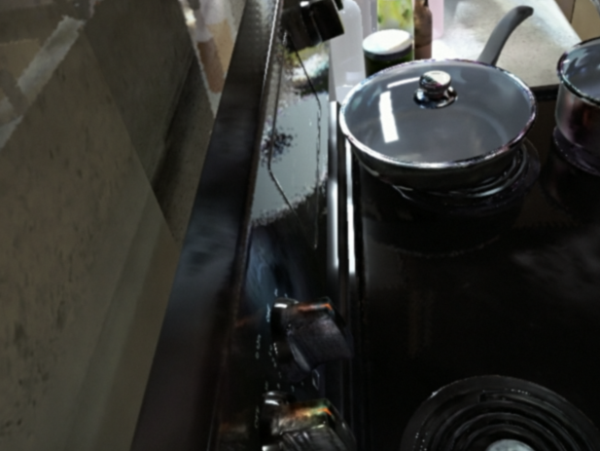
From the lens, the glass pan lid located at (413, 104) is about 78.7 cm away.
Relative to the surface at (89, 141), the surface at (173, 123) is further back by 17.7 cm.
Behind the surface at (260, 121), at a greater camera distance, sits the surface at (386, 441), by 9.9 cm.
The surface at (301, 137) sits 55.6 cm from the camera.
